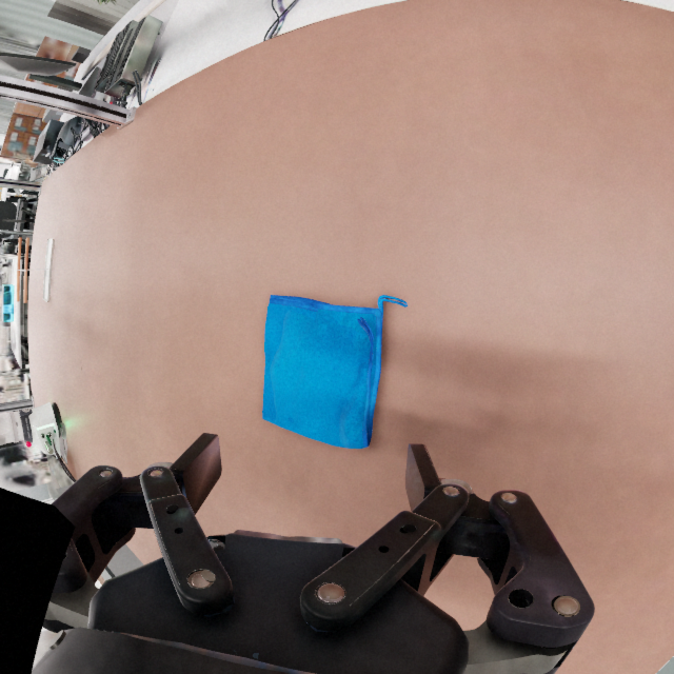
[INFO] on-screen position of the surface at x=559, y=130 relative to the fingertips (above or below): above
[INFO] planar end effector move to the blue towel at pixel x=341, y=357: right by 8 mm, up by 5 mm
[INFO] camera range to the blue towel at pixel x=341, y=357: 353 mm
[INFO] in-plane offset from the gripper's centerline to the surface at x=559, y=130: right by 210 mm, up by 230 mm
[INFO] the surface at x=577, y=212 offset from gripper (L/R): right by 213 mm
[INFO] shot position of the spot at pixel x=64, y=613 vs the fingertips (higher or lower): lower
